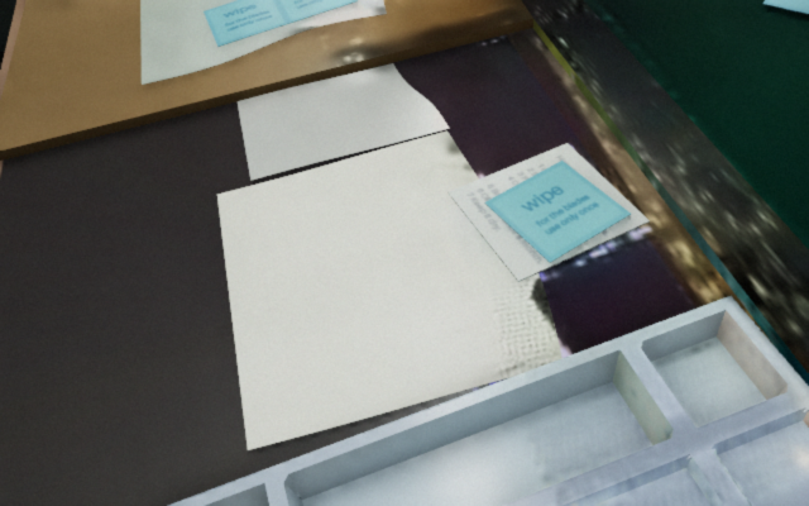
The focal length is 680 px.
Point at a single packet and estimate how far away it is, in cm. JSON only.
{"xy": [575, 209], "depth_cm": 34.3}
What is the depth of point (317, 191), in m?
0.38
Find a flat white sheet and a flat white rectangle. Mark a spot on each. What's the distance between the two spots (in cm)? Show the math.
Flat white sheet: pixel (363, 108), depth ≈ 42.0 cm
Flat white rectangle: pixel (338, 294), depth ≈ 32.9 cm
Gap across the image ≈ 11.0 cm
Depth gap = 42.0 − 32.9 = 9.1 cm
Total distance = √(gap across the image² + depth gap²) = √(11.0² + 9.1²) = 14.3 cm
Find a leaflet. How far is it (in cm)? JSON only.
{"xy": [492, 185], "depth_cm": 36.5}
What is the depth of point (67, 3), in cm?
55.0
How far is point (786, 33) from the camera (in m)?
0.42
